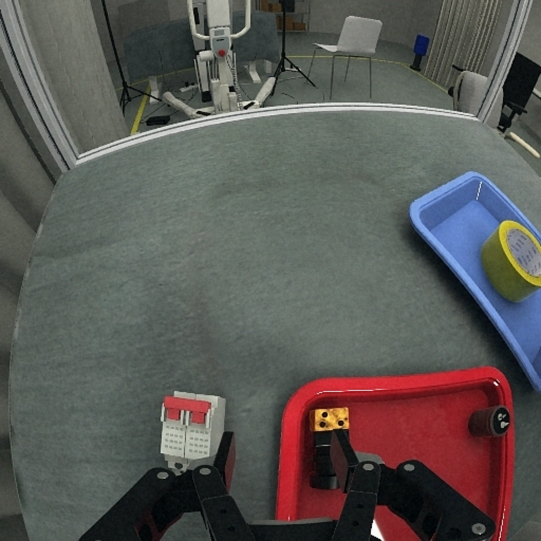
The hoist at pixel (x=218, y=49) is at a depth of one hundred twenty-one centimetres.
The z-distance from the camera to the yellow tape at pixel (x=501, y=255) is twenty-six centimetres.
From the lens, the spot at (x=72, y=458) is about eighteen centimetres away.
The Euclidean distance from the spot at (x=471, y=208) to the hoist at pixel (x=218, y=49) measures one hundred sixty-two centimetres.
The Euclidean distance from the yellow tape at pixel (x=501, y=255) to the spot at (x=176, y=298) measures forty-one centimetres.
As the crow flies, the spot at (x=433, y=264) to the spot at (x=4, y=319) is sixty-one centimetres.
